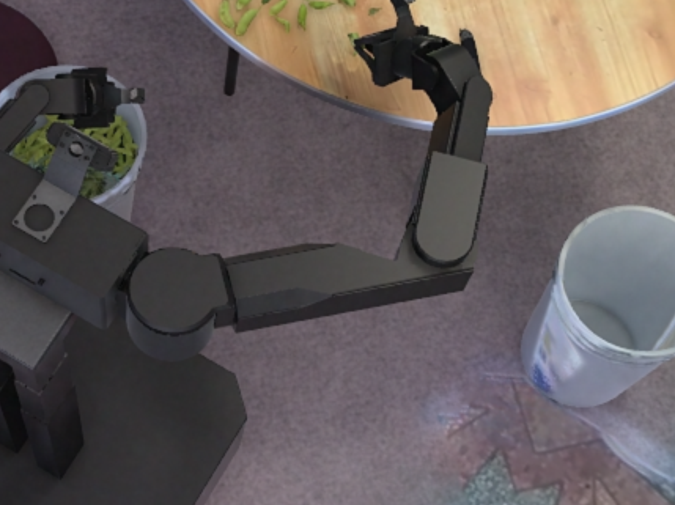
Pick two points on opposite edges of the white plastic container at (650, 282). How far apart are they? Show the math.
Actual size ≈ 29.1 cm
Edge pixels: (568, 236), (655, 366)
Size in pixels = sqrt((655 - 568)^2 + (366 - 236)^2) = 156 px
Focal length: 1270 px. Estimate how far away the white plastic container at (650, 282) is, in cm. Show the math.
Depth = focal length * actual size / size in pixels = 1270 * 29.1 / 156 = 236.9 cm
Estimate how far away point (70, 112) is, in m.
2.099
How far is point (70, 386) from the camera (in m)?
1.996
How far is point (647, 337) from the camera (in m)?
2.643
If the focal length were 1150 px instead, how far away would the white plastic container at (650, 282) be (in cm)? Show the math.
Depth = focal length * actual size / size in pixels = 1150 * 29.1 / 156 = 214.5 cm
